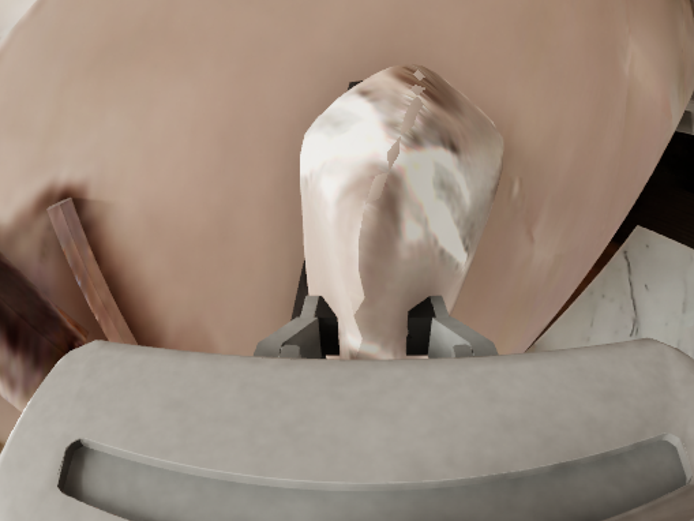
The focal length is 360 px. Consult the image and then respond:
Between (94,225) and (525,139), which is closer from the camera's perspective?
(94,225)

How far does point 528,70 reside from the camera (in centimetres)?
18.6

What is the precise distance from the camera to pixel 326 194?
0.379ft

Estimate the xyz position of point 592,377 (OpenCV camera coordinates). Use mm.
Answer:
(64, 31, 76)

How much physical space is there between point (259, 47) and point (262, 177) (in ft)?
0.19

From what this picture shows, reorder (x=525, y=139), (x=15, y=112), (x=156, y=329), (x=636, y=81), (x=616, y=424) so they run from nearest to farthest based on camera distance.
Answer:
(x=616, y=424) < (x=15, y=112) < (x=156, y=329) < (x=525, y=139) < (x=636, y=81)

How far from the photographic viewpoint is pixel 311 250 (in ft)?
0.46

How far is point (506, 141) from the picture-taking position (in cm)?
20.0

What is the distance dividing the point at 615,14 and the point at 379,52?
0.787ft

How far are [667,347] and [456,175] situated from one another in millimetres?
98

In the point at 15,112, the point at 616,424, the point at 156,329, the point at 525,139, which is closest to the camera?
the point at 616,424

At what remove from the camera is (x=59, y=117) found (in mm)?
110

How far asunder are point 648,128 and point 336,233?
372mm

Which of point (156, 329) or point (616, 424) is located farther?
point (156, 329)

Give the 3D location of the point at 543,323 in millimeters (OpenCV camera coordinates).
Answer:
(180, 59, 296)

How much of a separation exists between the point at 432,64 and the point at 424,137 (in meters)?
0.08

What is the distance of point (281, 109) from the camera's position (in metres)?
0.15

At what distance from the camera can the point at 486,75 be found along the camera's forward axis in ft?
0.58

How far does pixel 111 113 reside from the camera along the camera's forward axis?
0.12m

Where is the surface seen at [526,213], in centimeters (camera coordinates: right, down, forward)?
(12.6, -3.3, 23.1)

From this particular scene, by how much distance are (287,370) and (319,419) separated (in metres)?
0.02

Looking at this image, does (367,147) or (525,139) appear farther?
(525,139)

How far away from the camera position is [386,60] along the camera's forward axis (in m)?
0.15
